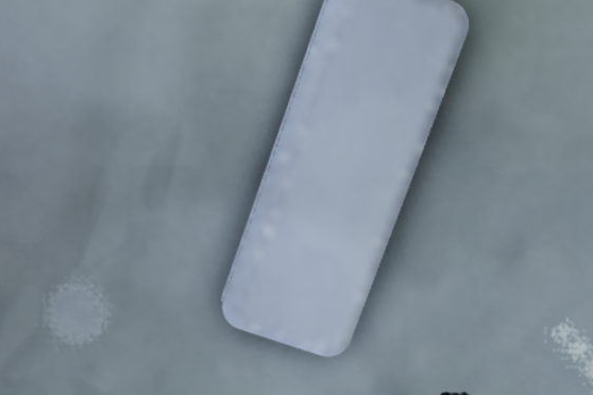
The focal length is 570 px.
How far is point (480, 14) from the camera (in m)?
0.208
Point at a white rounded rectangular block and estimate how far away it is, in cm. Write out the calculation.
Pixel: (346, 112)
Edges: (275, 140), (408, 187)
Size in pixels = sqrt((408 - 275)**2 + (187 - 140)**2) = 141 px
True size ~ 4.9 cm
Depth = focal length * true size / size in pixels = 570 * 4.9 / 141 = 19.8 cm
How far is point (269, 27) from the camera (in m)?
0.209
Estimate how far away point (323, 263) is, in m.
0.201
